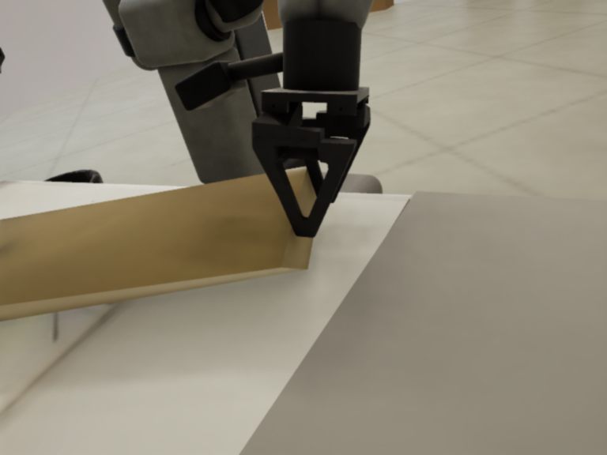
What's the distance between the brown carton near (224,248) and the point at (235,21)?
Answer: 61.3 centimeters.
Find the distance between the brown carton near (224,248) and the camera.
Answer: 33.8 centimeters.
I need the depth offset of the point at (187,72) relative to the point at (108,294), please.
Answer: 57.5 centimeters.
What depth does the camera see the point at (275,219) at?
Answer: 35.7 centimeters.
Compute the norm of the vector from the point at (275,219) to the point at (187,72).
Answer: 66.7 centimeters.
